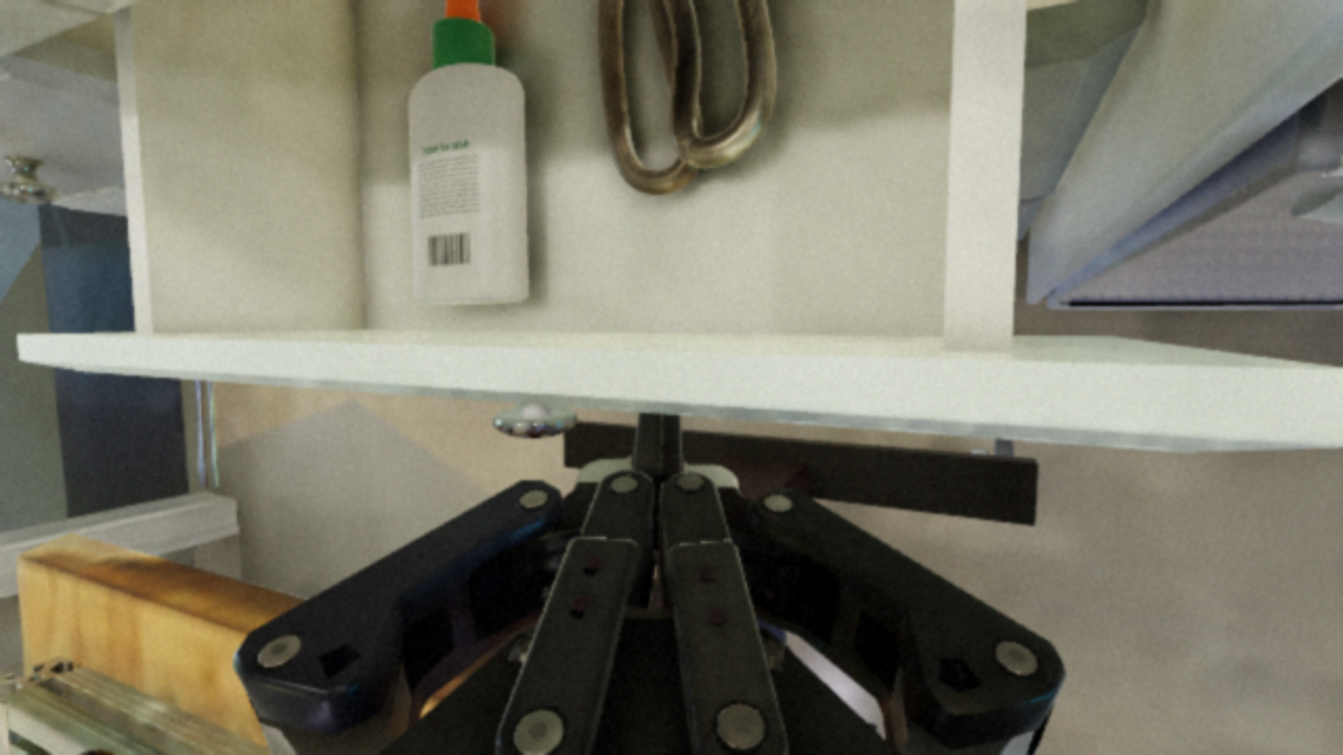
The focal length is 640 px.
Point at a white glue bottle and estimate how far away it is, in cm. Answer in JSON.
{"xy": [487, 204], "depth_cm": 26.5}
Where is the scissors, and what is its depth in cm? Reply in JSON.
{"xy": [756, 22], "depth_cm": 21.7}
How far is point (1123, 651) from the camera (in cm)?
82.9
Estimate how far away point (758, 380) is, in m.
0.117
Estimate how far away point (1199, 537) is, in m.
0.786
